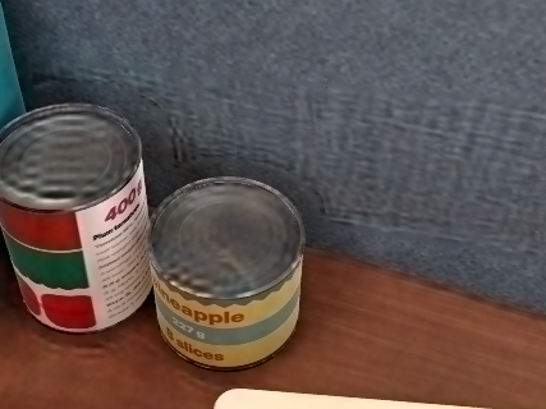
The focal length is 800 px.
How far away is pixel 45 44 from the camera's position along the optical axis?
35.5cm

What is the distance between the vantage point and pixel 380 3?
0.937ft

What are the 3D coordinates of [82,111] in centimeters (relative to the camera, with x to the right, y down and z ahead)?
(-8.1, -4.0, 33.8)

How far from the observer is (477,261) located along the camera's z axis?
1.196ft

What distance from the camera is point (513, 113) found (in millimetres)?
301

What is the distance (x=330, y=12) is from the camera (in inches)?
11.61

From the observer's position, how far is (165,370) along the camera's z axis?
1.130 ft

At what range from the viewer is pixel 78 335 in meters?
0.355

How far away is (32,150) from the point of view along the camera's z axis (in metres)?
0.323

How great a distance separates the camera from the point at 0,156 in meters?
0.319

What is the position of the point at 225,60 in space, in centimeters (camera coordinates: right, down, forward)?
(-2.0, -6.0, 32.8)
